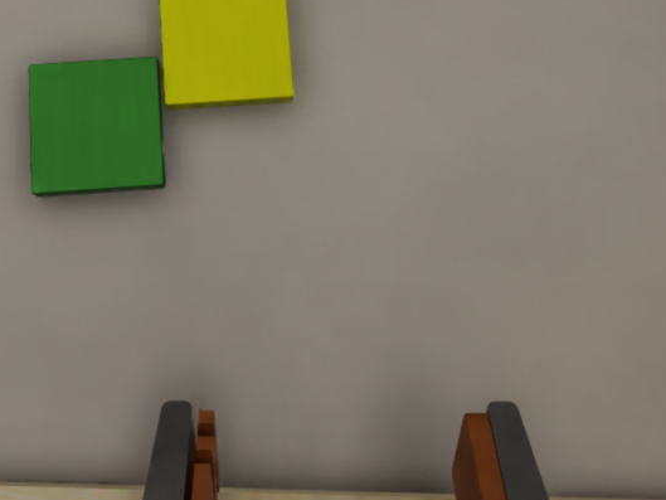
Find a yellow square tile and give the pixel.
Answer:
(217, 51)

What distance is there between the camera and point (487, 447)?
0.115m

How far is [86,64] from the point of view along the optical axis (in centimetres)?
16.5

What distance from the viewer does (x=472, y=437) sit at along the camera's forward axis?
0.382ft

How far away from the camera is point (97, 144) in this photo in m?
0.164

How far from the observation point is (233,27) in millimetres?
168

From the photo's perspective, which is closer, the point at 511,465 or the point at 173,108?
the point at 511,465

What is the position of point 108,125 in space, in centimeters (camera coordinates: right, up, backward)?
(-4.2, 2.4, -16.4)

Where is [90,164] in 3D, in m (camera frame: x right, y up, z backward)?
(-0.045, 0.016, -0.163)

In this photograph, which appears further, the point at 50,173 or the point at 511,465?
the point at 50,173

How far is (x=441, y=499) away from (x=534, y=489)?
51mm

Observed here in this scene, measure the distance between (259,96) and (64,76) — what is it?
1.47 inches

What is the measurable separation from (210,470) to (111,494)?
5.2 cm

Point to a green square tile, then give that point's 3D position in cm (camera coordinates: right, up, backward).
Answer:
[87,154], at (-4.6, 1.8, -16.3)

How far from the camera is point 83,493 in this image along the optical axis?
154 mm

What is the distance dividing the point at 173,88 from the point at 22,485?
7.7 cm

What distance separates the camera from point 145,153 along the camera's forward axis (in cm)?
16.4

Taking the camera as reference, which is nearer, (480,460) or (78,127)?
(480,460)

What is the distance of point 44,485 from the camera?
156 mm
